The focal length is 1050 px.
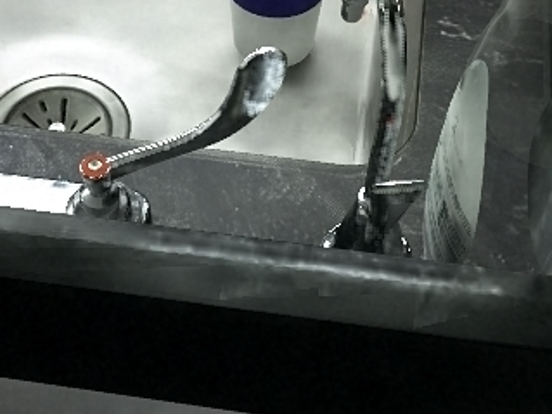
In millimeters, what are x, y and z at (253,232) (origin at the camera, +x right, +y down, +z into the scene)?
(-13, 14, 583)

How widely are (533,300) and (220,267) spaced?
5.18 inches

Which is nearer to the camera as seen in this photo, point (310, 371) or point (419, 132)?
point (310, 371)

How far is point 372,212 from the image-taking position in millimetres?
499

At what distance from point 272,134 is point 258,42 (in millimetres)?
73

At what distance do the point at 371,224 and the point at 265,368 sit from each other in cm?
9.0

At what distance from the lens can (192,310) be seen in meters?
0.443

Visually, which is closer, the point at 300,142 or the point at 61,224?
the point at 61,224

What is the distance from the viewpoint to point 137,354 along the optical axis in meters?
0.483

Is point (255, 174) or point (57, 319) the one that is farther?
point (255, 174)

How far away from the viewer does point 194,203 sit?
0.593 m

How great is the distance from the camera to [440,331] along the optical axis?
1.425 ft

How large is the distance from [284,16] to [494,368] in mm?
409

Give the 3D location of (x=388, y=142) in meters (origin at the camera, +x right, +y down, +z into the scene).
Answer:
(0.052, -0.030, 0.491)

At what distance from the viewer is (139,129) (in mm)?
817

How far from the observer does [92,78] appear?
846 millimetres

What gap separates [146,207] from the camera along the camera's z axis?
574mm
